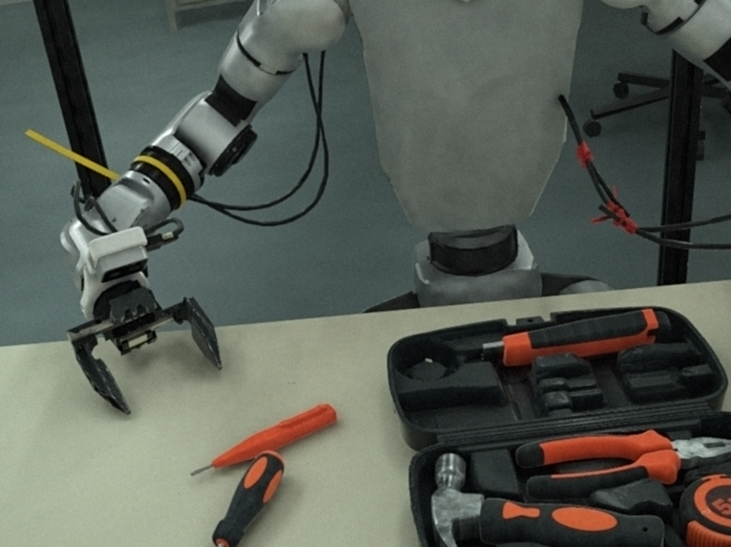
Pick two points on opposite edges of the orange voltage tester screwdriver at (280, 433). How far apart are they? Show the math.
True span ≈ 12.4 cm
Opposite edges: (191, 475), (334, 409)
Apparent span = √((334 − 191)² + (475 − 409)²) = 157 px
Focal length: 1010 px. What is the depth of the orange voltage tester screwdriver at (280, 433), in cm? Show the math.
Depth = focal length × true span / apparent span = 1010 × 12.4 / 157 = 79.8 cm
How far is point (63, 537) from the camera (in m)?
0.73
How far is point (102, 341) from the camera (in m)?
0.95
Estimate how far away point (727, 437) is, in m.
0.72
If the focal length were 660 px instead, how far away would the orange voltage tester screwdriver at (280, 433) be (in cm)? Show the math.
Depth = focal length × true span / apparent span = 660 × 12.4 / 157 = 52.1 cm
